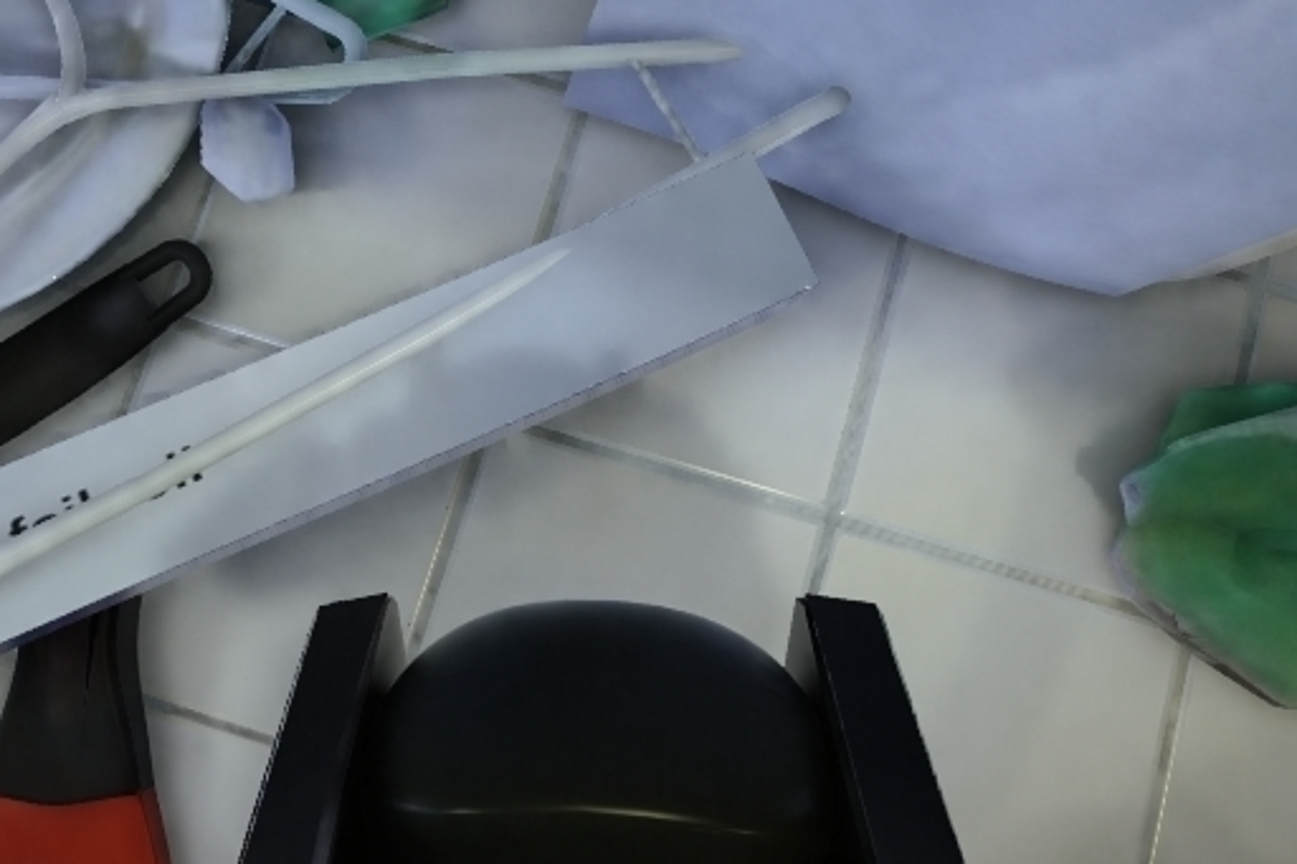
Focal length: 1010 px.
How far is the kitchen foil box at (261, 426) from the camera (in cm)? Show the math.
True span ≈ 4.6 cm
Edges: (236, 370), (304, 524)
Span in pixels = √((304 − 236)² + (524 − 370)²) = 168 px
Distance from the camera = focal length × true span / span in pixels = 1010 × 4.6 / 168 = 27.7 cm
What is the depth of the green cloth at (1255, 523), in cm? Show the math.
True span ≈ 9.1 cm
Edges: (1255, 383), (1255, 693)
Span in pixels = 693 − 383 = 310 px
Distance from the camera = focal length × true span / span in pixels = 1010 × 9.1 / 310 = 29.6 cm
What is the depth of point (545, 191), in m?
0.33
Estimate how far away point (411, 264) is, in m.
0.33
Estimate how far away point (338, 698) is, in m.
0.08
